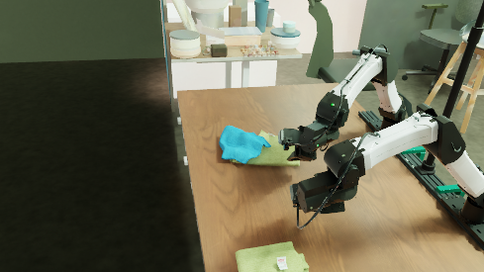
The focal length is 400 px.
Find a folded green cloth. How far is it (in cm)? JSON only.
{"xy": [286, 262], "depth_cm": 90.0}
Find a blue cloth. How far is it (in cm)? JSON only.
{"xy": [249, 147], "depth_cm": 141.9}
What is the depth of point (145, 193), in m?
2.40
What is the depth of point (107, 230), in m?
2.13
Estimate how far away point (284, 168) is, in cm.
136.6
